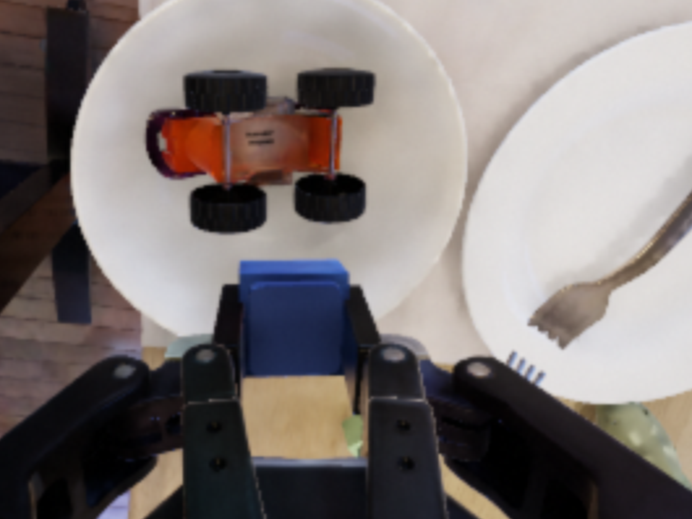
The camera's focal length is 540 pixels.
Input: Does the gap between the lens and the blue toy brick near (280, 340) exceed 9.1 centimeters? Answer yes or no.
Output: yes
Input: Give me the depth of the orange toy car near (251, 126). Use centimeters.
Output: 19.7 centimeters
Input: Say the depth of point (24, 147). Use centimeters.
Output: 103.1 centimeters
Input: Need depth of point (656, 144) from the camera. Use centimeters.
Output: 25.5 centimeters
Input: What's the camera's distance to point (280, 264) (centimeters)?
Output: 16.7 centimeters
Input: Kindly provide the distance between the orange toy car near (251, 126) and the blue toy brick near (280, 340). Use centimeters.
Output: 8.6 centimeters
